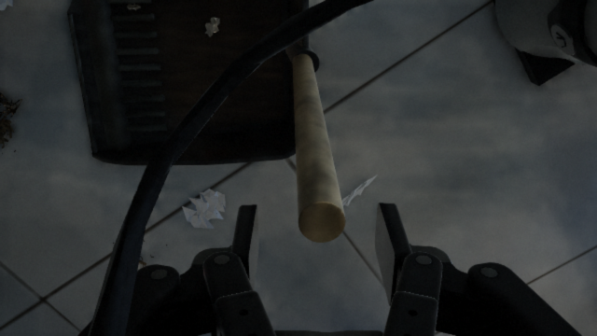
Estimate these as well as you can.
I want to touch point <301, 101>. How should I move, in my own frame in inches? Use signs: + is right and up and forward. (-0.2, 0.1, 6.1)
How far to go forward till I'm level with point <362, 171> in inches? 16.1
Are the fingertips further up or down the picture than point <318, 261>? up
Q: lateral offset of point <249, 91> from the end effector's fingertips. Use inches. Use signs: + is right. -2.6
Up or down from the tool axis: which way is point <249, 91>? down
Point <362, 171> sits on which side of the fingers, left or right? right
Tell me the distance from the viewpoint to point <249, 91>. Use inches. 23.1
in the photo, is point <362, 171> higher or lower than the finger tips higher
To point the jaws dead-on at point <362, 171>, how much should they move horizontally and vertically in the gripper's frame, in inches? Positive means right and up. (3.0, -6.6)
